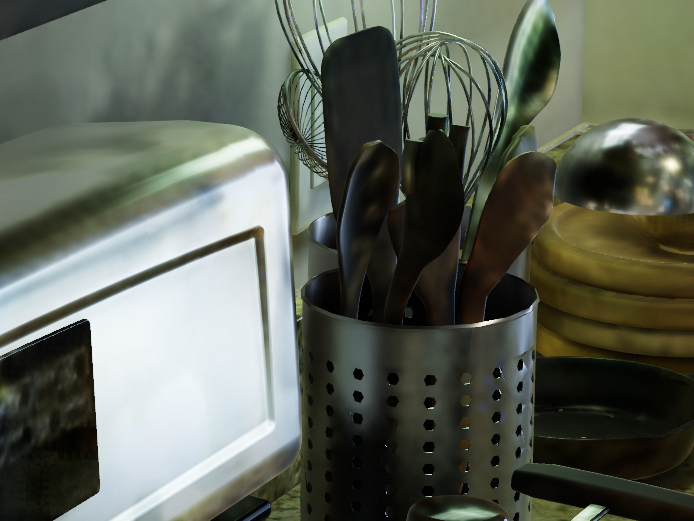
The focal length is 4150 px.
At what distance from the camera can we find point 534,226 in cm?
216.0

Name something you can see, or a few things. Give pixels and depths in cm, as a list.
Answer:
- wooden spoon (509,194): 215.9 cm
- silver ladle (672,174): 218.1 cm
- dark kitchen utensil (437,152): 197.6 cm
- large pan (579,492): 199.7 cm

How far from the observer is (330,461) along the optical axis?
209.7 cm

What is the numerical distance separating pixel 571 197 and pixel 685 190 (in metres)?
0.061

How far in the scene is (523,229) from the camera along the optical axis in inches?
84.95

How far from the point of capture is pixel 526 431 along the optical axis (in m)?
2.110

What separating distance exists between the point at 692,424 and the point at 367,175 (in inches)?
15.76

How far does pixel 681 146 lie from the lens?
2194mm

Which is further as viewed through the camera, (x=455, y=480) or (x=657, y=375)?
(x=657, y=375)

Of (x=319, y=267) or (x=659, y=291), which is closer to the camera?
(x=319, y=267)

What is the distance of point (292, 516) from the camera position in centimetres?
233.0

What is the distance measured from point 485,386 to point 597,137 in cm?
18.8

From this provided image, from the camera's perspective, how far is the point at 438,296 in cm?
212.5

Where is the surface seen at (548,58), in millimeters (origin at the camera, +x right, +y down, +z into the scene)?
(112, -113, 2317)

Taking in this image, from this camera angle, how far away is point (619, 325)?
8.402ft

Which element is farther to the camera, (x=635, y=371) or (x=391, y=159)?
(x=635, y=371)

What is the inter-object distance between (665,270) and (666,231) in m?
0.034

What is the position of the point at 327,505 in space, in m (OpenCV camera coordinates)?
(-0.010, 0.124, 2.105)
